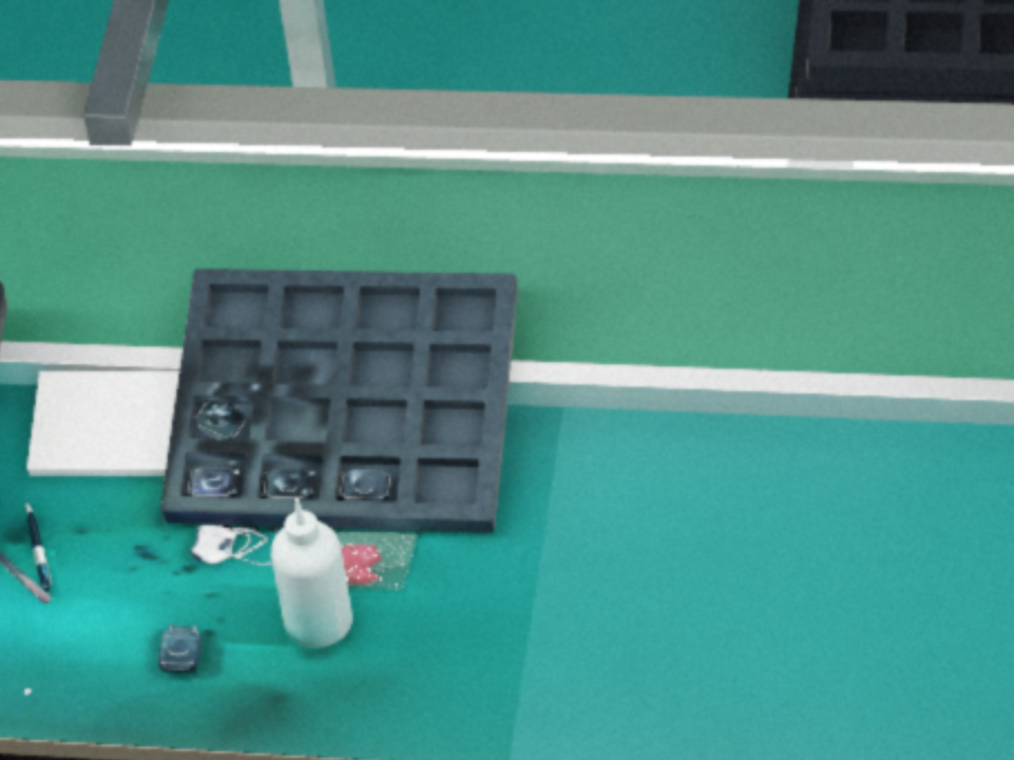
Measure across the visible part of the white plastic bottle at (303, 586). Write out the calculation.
True size ≈ 7.1 cm
Edge pixels: (277, 591), (346, 580)
Size in pixels = √((346 − 277)² + (591 − 580)²) = 70 px
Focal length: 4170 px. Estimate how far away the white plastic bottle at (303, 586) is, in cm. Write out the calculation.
Depth = focal length × true size ÷ size in pixels = 4170 × 7.1 ÷ 70 = 423.0 cm
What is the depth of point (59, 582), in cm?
441.4
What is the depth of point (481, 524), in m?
4.354
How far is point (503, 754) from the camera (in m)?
4.186
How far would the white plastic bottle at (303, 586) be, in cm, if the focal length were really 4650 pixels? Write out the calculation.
Depth = focal length × true size ÷ size in pixels = 4650 × 7.1 ÷ 70 = 471.6 cm
